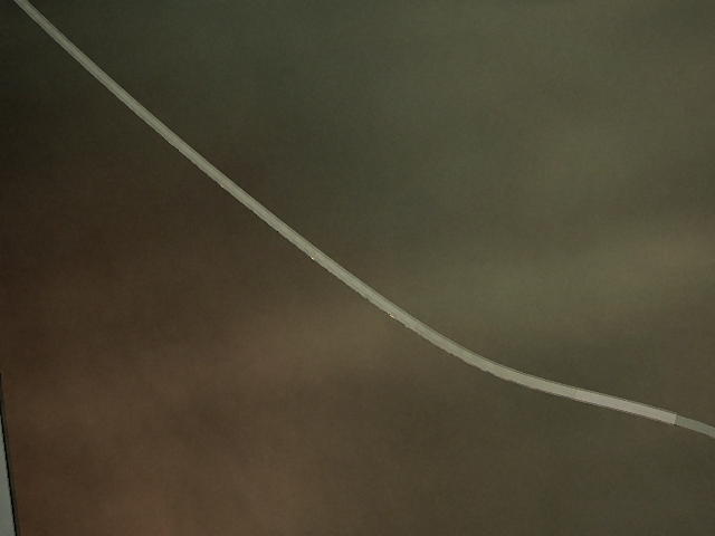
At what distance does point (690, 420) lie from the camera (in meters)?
0.641

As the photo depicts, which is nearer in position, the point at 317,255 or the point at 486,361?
the point at 486,361

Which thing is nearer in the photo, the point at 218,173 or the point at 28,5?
the point at 218,173

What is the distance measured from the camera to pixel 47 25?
0.848 m

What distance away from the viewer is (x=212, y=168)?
0.773m

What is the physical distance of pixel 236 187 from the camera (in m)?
0.763

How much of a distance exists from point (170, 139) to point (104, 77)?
2.12 inches

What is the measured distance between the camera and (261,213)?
2.461 feet

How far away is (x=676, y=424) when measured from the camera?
0.642 meters

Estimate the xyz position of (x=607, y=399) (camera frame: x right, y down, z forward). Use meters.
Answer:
(0.087, 0.046, 0.647)

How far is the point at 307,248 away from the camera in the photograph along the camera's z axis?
0.732m

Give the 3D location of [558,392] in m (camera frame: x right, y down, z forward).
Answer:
(0.071, 0.044, 0.653)

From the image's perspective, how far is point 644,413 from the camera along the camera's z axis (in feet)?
2.113

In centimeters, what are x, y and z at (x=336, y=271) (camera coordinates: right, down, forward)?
(-0.8, 0.2, 72.0)

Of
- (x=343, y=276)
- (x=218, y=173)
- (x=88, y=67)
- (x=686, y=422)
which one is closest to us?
(x=686, y=422)

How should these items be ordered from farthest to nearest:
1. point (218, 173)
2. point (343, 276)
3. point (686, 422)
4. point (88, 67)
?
1. point (88, 67)
2. point (218, 173)
3. point (343, 276)
4. point (686, 422)

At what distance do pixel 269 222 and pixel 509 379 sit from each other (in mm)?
137

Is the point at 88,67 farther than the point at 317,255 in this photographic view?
Yes

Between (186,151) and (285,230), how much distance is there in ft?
0.229

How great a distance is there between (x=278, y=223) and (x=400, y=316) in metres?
0.077

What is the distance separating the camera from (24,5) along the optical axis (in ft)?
2.819
